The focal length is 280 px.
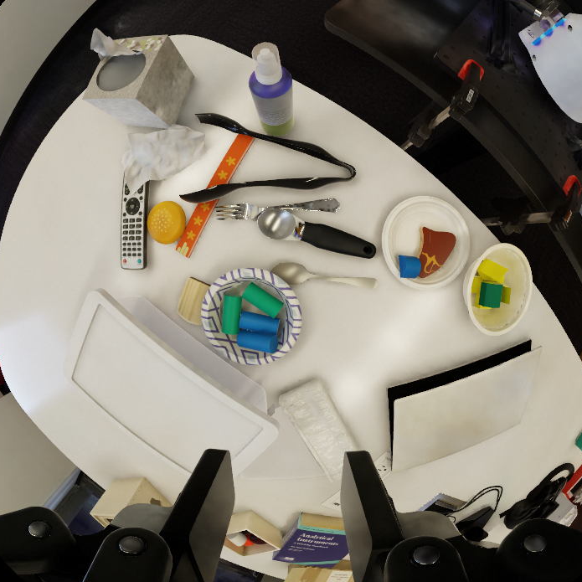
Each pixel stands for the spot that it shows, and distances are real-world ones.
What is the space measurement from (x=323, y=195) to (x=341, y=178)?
1.60 inches

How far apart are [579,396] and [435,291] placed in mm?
698

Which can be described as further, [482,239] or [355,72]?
[355,72]

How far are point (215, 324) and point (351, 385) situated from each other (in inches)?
9.96

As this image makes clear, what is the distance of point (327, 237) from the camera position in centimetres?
39.5

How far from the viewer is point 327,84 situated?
3.340 ft

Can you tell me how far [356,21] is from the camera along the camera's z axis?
0.225m

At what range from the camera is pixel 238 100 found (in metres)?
0.384

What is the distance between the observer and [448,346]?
0.448 metres

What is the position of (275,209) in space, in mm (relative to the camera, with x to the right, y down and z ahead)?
(-24, -120, 402)

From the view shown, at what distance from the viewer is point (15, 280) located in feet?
1.490

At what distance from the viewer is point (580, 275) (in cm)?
27.7

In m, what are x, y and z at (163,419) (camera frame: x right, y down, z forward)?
(-0.189, 0.191, 0.358)

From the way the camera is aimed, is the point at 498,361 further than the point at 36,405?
No

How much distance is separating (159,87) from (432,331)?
0.590m

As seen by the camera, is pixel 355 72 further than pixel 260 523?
Yes

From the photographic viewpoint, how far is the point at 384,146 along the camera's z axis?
0.392 meters

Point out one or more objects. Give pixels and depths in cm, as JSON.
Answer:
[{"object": "remote control", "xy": [133, 221], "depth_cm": 40.1}, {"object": "green cylinder", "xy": [257, 293], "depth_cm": 40.6}, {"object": "orange strip", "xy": [202, 212], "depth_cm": 41.5}, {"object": "flat rectangular slab", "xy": [489, 399], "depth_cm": 42.6}, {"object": "silver spoon", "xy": [294, 276], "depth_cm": 43.1}]
